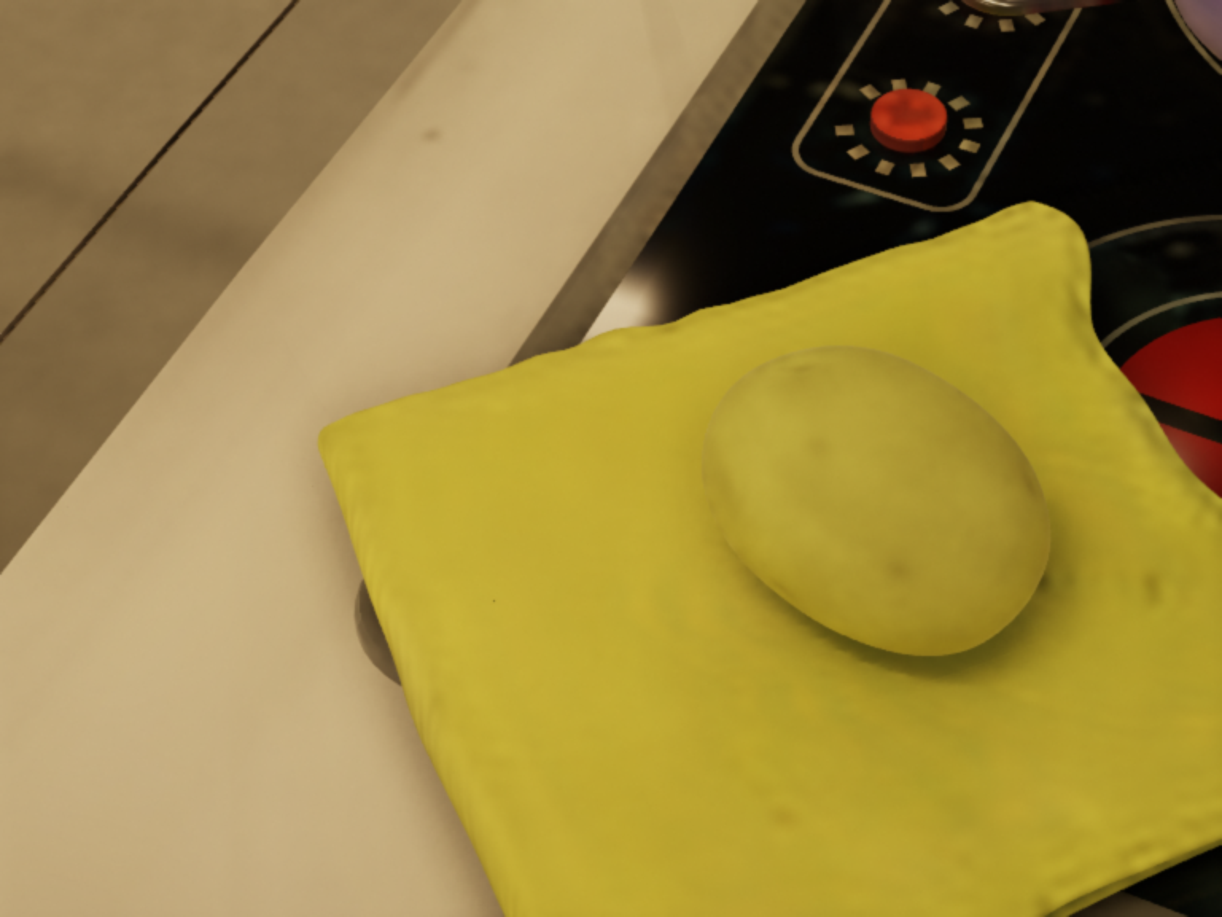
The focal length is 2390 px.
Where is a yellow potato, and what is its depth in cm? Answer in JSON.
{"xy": [867, 472], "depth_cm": 28.1}
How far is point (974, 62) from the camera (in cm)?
38.1
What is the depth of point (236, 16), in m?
1.43
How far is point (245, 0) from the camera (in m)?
1.44
